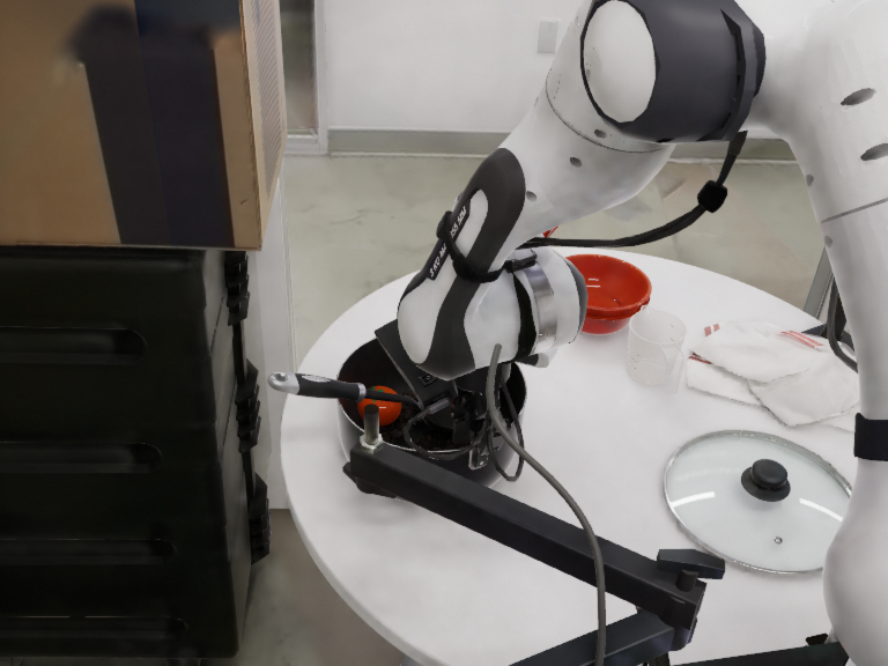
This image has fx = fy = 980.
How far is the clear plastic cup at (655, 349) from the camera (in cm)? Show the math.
Real span ~ 11.2 cm
Opposite edges: (653, 385), (659, 309)
Span in the image = sqrt((659 - 653)**2 + (385 - 309)**2) = 76 px
Distance = focal length * real span / span in the image = 980 * 11.2 / 76 = 144.4 cm
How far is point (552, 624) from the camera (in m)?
1.090
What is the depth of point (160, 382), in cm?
138.9
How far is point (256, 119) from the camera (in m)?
1.231
